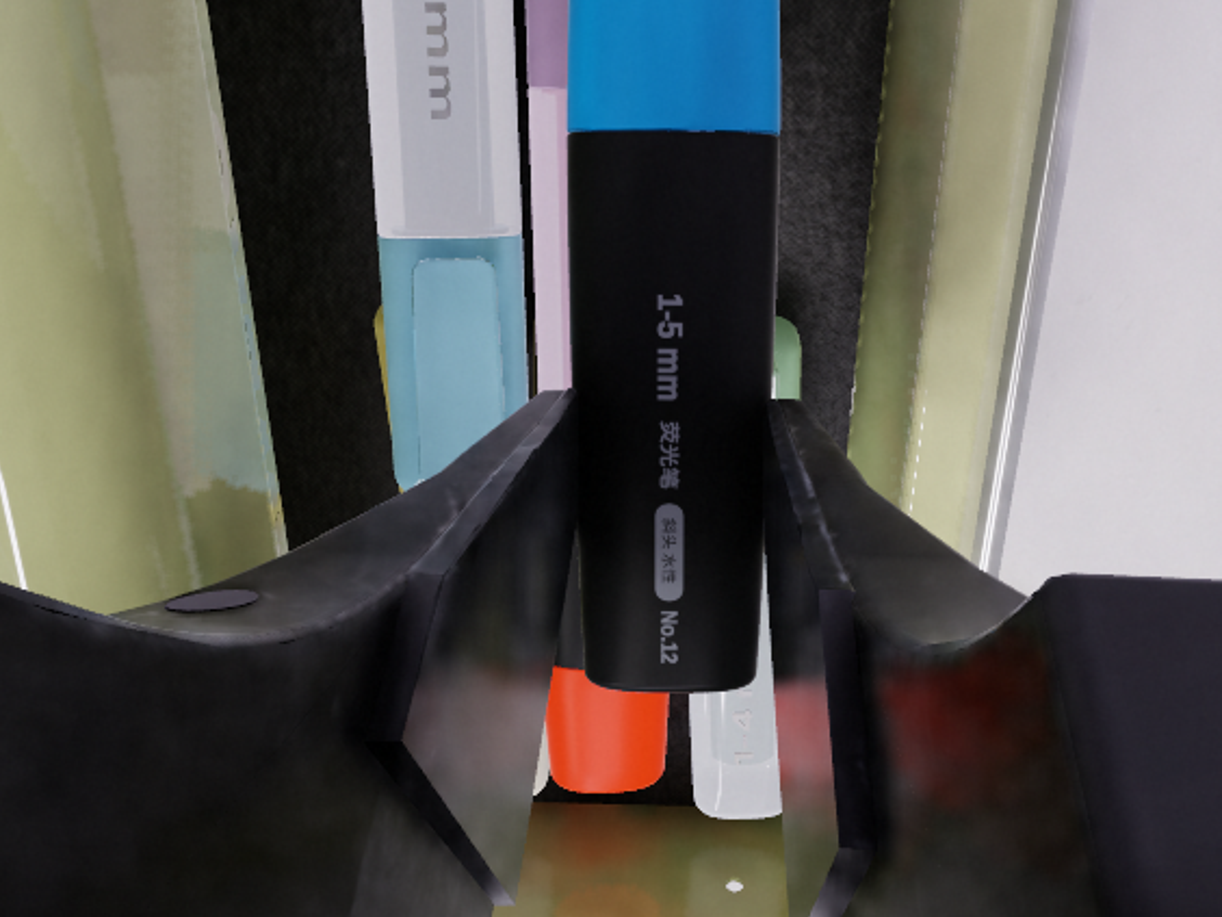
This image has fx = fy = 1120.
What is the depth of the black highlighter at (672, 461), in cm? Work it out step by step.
Real size ≈ 7.3 cm
Edges: (672, 130), (672, 693)
Size in the image = 693 - 130 = 563 px
Depth = focal length · real size / size in the image = 1120 · 7.3 / 563 = 14.5 cm
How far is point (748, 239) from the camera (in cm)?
13.9
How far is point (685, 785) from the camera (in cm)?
26.8
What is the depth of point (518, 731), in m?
0.118
